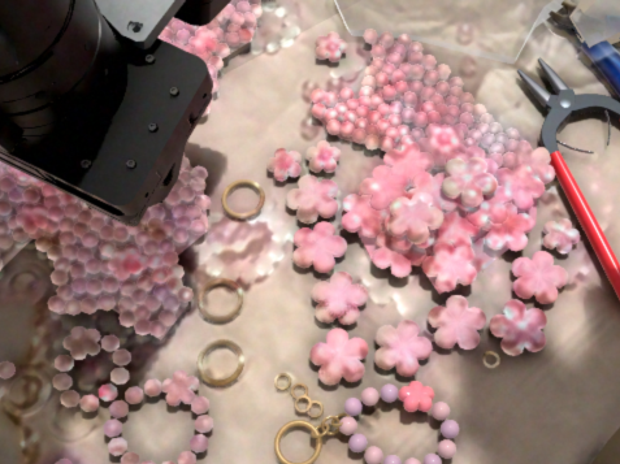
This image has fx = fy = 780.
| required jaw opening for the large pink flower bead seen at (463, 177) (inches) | 1.0 |
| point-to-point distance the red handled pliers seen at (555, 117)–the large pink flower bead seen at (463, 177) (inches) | 2.7 |
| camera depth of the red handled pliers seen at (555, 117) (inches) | 16.4 |
